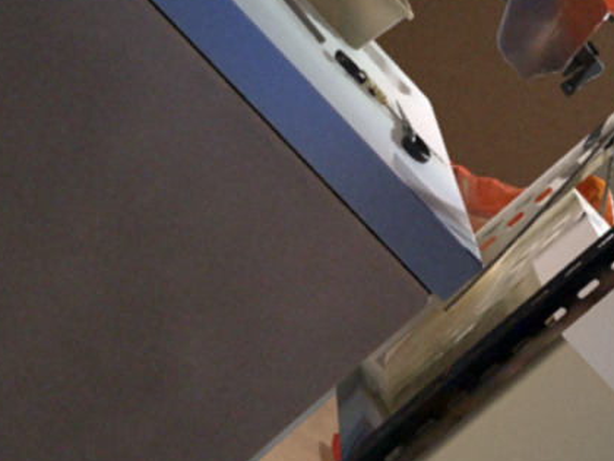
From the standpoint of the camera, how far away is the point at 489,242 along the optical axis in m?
2.406

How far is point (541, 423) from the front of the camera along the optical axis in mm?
2020

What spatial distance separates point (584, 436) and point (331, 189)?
0.380m

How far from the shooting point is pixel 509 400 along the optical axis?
2.011m

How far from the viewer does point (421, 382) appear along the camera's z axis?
2.184 m

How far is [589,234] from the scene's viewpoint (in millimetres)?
2144

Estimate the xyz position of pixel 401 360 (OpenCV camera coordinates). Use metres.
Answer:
(0.114, 0.158, 2.295)

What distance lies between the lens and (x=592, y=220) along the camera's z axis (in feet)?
7.255

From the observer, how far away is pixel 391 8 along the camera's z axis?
2380 millimetres

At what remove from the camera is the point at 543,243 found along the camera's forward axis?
2238mm

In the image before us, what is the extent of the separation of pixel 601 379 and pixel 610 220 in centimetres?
50.1

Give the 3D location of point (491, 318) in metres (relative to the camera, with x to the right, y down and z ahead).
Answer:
(0.212, 0.101, 2.174)

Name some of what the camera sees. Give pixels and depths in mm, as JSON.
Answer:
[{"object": "black handled scissors", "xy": [408, 139], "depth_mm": 2141}]

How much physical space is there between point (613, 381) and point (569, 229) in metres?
0.268

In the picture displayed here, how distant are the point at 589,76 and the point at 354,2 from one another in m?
0.468
